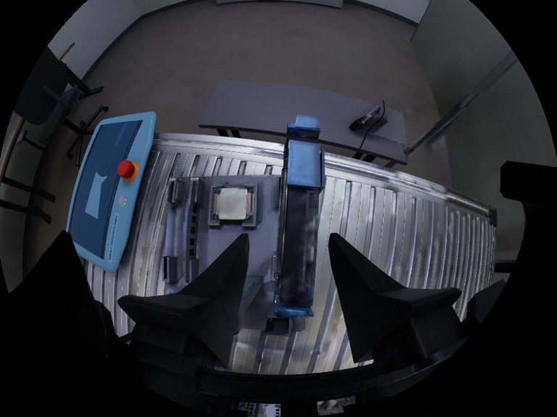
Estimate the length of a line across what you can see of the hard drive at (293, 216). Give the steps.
Physical size ≈ 2.1 cm
Opposite edges: (278, 215), (318, 218)
Size in the image = √((318 - 278)² + (218 - 215)²) = 40 px
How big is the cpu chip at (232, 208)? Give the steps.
Physical size ≈ 4.5 cm
Opposite edges: (232, 187), (232, 220)
Size in the image = 220 - 187 = 33 px
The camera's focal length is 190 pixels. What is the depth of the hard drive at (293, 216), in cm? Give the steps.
Depth = focal length · physical size / size in the image = 190 · 2.1 / 40 = 10.0 cm
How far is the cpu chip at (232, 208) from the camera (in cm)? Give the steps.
Depth = focal length · physical size / size in the image = 190 · 4.5 / 33 = 25.9 cm
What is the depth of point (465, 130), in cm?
77.9
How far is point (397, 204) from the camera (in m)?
0.265
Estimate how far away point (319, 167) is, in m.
0.104
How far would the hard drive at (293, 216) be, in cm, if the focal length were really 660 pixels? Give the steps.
Depth = focal length · physical size / size in the image = 660 · 2.1 / 40 = 34.6 cm
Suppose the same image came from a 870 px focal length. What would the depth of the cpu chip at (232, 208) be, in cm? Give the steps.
Depth = focal length · physical size / size in the image = 870 · 4.5 / 33 = 118.6 cm
